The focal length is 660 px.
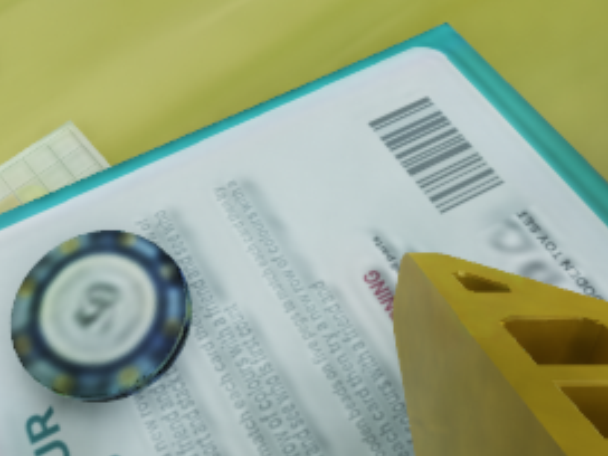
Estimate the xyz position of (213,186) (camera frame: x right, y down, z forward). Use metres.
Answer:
(-0.024, -0.011, 0.172)

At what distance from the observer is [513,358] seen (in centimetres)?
6.5

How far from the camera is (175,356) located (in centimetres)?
14.8

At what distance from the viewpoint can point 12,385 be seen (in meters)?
0.15

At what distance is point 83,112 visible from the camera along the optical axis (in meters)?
0.23

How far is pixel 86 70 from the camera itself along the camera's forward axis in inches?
9.38

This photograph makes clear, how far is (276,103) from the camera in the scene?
7.28 inches

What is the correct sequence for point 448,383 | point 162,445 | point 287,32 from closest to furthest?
1. point 448,383
2. point 162,445
3. point 287,32

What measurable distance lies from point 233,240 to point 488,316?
9.9cm

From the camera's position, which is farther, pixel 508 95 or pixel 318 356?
pixel 508 95

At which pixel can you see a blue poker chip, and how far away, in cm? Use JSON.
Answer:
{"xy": [79, 307], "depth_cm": 14.8}

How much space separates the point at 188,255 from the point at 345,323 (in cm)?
4.1

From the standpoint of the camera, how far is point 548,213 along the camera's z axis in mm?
170

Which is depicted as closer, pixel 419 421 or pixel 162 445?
pixel 419 421

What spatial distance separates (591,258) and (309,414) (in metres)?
0.08

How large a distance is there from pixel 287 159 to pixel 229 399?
0.06 metres

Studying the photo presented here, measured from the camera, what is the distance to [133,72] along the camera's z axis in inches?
9.37

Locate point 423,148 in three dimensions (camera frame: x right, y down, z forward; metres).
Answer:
(0.031, -0.021, 0.179)
